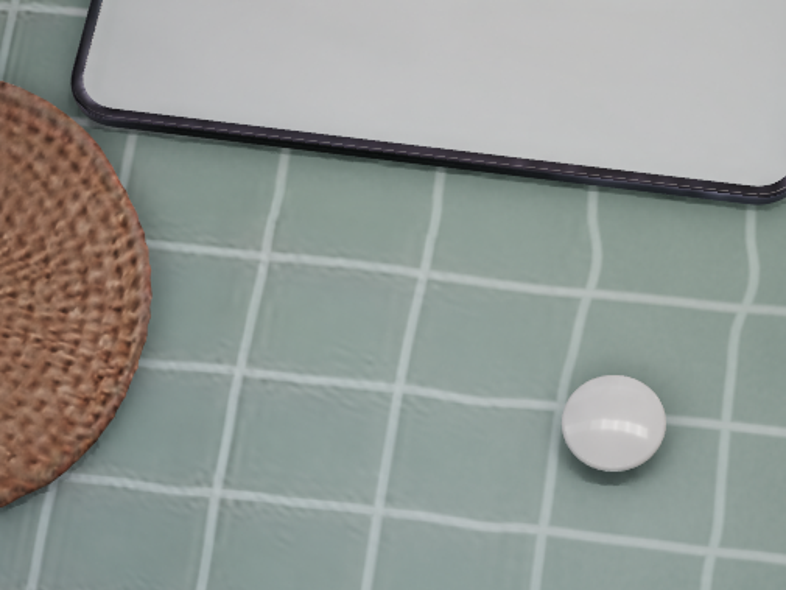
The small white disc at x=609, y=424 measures 0.029 m across.
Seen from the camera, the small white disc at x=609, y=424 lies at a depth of 0.796 m.
